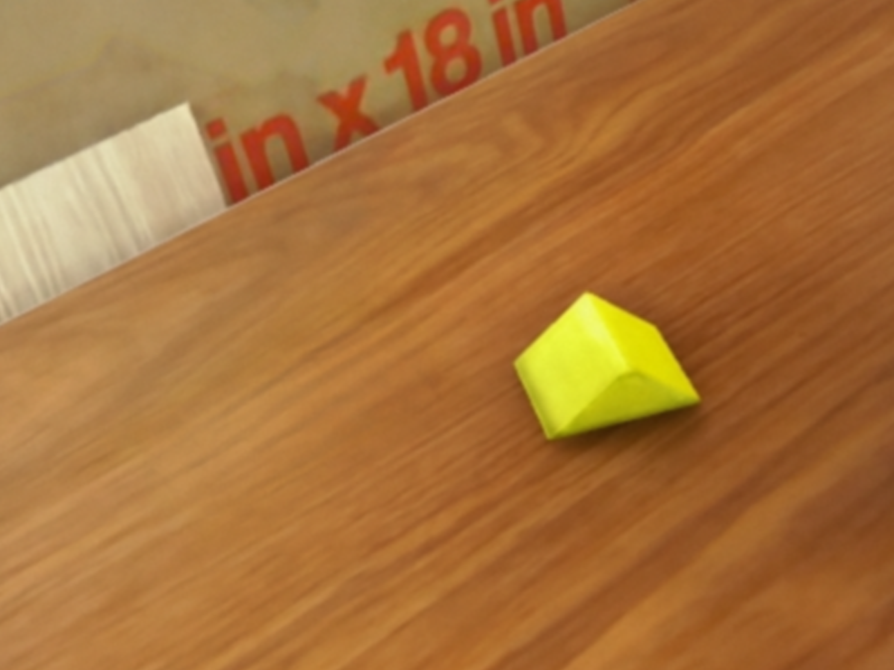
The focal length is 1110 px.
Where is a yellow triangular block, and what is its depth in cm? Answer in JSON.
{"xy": [628, 359], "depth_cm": 26.9}
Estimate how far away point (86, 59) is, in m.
0.355
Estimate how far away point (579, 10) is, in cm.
44.2
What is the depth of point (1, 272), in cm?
36.3
